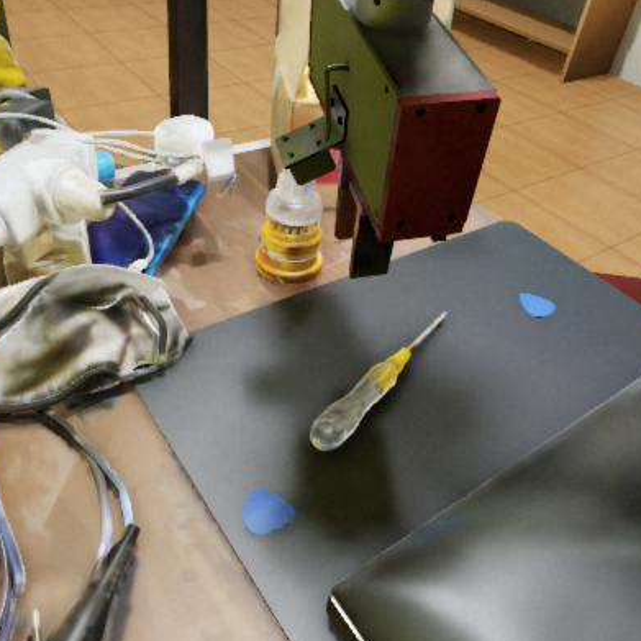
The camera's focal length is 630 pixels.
Give me the depth of the crumpled grey rag located at (120, 331). Report lengths in cm. Answer: approx. 41.1 cm
How far from pixel (445, 315) is the clear bit set cover located at (286, 204), in cm? Answer: approx. 15.1 cm
Nearer to camera: the clear bit set cover located at (286, 204), or the clear handled yellow screwdriver located at (328, 433)? Answer: the clear handled yellow screwdriver
